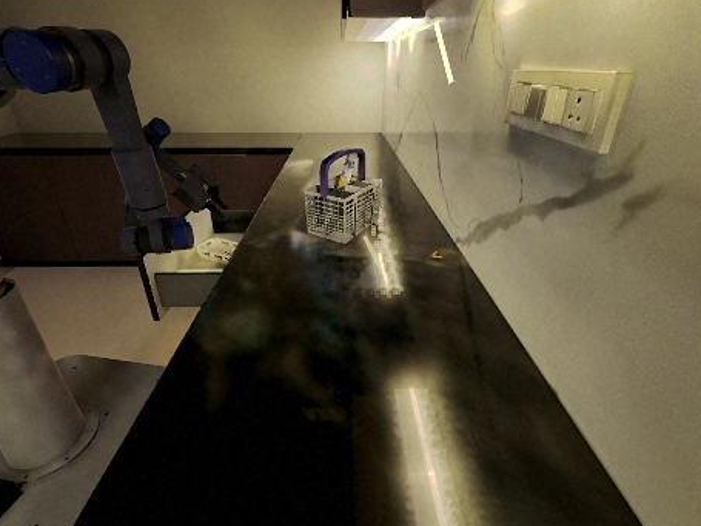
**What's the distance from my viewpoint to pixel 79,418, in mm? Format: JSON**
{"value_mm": 1061}

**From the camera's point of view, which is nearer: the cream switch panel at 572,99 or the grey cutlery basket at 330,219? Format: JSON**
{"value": "cream switch panel"}

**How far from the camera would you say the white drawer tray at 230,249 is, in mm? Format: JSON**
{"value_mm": 1394}

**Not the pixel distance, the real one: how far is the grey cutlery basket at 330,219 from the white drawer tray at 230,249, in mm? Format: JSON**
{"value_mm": 567}

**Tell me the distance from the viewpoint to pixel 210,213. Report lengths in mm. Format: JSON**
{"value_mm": 1504}

